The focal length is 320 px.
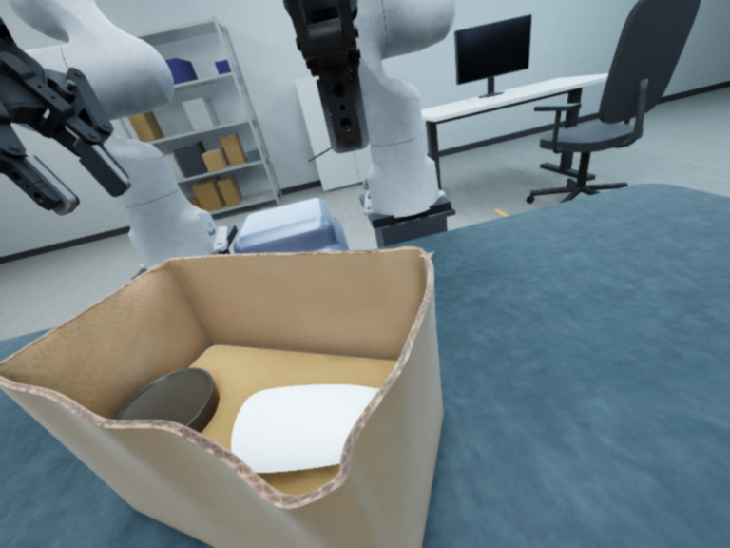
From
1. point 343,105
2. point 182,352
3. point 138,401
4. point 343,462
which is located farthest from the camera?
point 182,352

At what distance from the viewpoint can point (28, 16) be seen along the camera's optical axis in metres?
0.485

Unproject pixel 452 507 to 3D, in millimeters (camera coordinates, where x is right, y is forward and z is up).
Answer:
(60, 215, -159)

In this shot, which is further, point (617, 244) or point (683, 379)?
point (617, 244)

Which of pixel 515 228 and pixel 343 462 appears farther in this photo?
pixel 515 228

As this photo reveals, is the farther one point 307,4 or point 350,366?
point 350,366

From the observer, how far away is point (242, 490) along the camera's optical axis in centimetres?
12.1

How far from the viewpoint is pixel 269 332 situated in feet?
0.944

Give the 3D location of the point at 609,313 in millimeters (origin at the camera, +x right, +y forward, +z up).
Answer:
(260, 335, -42)

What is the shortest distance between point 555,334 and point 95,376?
15.87 inches

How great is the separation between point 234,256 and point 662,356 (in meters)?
0.382

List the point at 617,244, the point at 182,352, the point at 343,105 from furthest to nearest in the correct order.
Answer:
the point at 617,244, the point at 182,352, the point at 343,105

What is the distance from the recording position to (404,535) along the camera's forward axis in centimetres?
15.6

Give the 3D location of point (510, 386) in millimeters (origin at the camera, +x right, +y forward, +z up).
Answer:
(132, 284, -102)

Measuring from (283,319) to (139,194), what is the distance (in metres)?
0.482

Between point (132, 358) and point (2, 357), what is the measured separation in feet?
1.553

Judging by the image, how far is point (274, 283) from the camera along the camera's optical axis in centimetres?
25.5

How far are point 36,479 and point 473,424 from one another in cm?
40.8

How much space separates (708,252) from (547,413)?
33.4 centimetres

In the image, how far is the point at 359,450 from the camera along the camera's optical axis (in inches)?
4.09

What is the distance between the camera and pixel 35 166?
8.53 inches

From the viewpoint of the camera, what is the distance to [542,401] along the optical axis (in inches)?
10.49

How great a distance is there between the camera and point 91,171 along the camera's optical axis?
0.870ft
